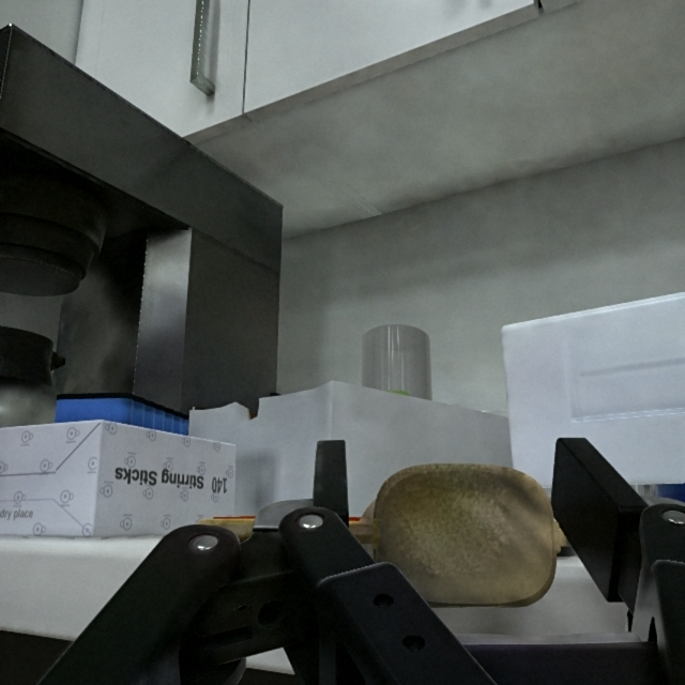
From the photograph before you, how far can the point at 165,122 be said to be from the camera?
32.70 inches

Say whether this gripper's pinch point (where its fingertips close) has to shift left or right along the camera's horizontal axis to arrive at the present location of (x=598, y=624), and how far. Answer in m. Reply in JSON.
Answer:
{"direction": "right", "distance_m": 0.042}

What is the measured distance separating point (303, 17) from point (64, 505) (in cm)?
60.9

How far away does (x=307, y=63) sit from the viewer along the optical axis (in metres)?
0.722

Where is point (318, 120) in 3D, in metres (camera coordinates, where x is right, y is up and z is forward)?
(-0.029, 0.269, 0.778)

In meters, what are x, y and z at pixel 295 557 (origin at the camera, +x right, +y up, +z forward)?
(-0.008, -0.036, 0.107)

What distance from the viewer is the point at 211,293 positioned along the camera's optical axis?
2.518 ft

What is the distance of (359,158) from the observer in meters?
0.862

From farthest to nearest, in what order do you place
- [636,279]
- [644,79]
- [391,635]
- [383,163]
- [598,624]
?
[383,163] → [636,279] → [644,79] → [598,624] → [391,635]

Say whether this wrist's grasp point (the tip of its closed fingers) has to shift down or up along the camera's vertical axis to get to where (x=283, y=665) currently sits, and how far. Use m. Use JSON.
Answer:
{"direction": "down", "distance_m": 0.077}

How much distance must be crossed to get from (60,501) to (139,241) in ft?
1.413

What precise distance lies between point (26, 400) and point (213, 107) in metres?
0.422

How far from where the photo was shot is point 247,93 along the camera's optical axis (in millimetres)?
762

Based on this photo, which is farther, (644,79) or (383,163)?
(383,163)

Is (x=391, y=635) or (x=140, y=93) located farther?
(x=140, y=93)

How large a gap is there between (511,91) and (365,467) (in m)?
0.461

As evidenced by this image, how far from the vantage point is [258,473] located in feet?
1.883

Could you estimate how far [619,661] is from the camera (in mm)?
87

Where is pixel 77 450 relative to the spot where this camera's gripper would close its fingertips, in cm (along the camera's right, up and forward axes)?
(-18.3, -3.1, 21.1)

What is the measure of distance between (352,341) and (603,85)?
1.589 feet

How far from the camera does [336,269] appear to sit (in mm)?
1041

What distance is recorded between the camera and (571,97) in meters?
0.734

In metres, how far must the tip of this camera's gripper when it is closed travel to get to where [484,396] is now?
0.719

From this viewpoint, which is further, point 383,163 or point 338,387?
point 383,163

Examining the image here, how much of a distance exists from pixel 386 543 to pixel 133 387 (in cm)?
62.4

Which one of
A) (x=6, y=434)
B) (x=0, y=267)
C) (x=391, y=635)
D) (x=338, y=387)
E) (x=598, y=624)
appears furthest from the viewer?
(x=0, y=267)

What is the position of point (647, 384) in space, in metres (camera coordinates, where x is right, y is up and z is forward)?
(0.164, -0.023, 0.346)
